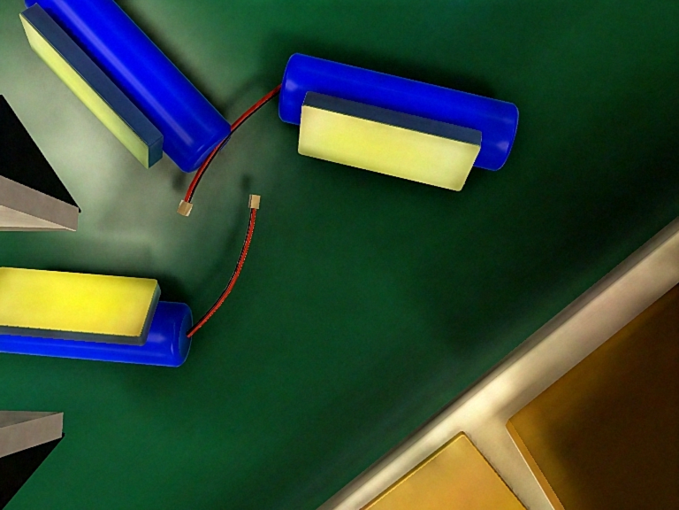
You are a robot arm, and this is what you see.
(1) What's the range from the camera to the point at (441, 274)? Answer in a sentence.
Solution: That's 19.1 cm.
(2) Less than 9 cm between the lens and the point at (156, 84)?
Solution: no
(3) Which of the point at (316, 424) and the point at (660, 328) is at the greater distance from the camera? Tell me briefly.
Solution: The point at (316, 424), by depth.
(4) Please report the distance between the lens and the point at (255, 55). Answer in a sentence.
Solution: The depth is 18.4 cm.
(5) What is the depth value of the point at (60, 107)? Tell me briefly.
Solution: Looks like 18.9 cm.
